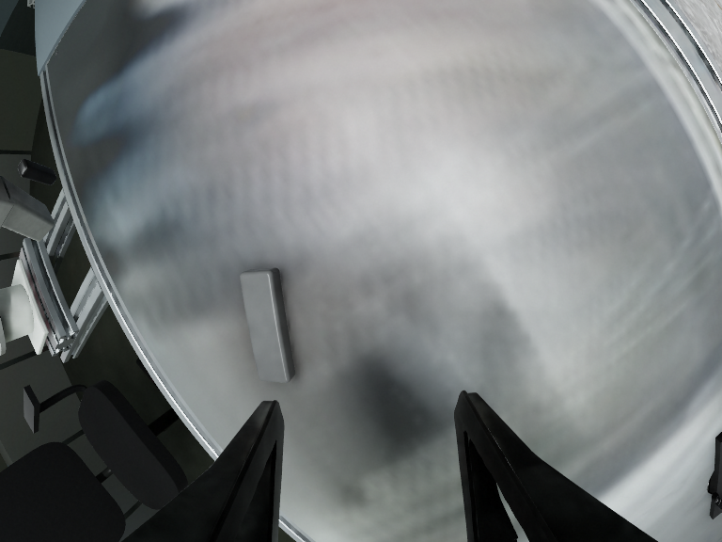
(1) Check whether the distance from the camera to the grey block at pixel (267, 291) is below 30 cm. (yes/no)
Solution: yes
(2) is pixel (54, 63) more distant from the lens than pixel (561, 391)
(yes/no)
Solution: yes
(3) How far would I have to move to get from the grey block at pixel (267, 291) to pixel (54, 63) in a straight line? Tell me briefly.
Solution: Somewhere around 46.3 cm.
(4) Is it the case that pixel (48, 105) lies farther from the camera than pixel (543, 384)? (yes/no)
Solution: yes
(5) How far does the camera sit from pixel (164, 168)? Tell me briefly.
Solution: It's 21.0 cm away.
(6) Tell me how far into the scene pixel (272, 40) sits, measured from the camera. Tell me briefly.
Solution: Roughly 17.6 cm from the viewpoint.
(7) Measure how far pixel (48, 105) and pixel (543, 384) are from each other. Tell me briefly.
Solution: About 60.8 cm, straight-line.
